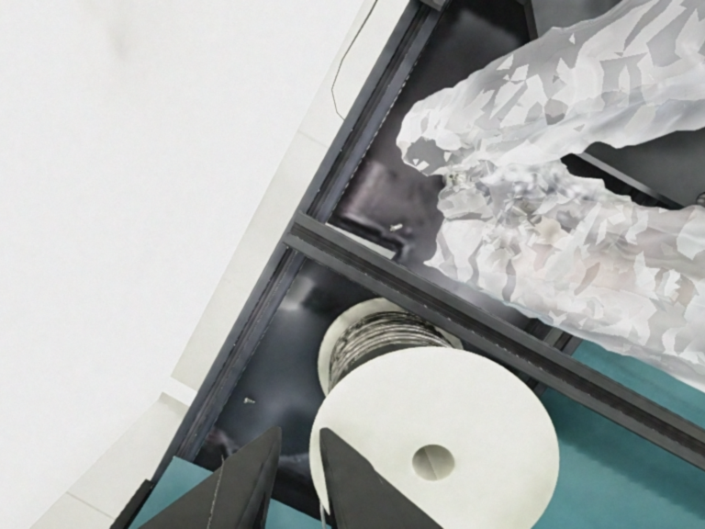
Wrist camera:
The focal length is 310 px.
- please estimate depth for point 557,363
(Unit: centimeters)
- 18.3 centimetres.
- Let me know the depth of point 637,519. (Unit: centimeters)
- 24.4 centimetres.
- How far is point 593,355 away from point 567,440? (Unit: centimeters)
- 6.1 centimetres.
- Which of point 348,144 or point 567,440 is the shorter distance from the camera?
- Point 348,144.
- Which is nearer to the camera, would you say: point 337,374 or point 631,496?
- Point 337,374.
